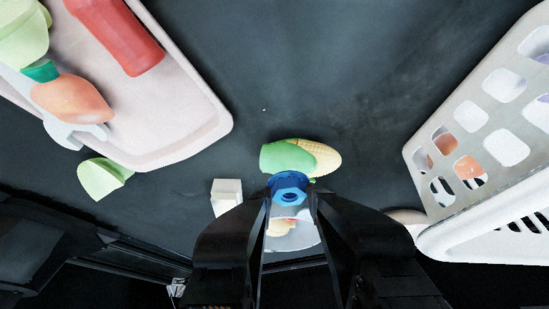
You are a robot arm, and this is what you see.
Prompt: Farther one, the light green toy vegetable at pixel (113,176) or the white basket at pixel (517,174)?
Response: the light green toy vegetable

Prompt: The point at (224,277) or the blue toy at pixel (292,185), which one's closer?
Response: the point at (224,277)

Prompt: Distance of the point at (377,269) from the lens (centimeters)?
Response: ~6.5 centimeters

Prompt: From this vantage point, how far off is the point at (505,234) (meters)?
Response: ~0.182 meters

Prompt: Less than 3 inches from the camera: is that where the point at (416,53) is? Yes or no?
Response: no

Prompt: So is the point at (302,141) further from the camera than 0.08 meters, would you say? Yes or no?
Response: yes

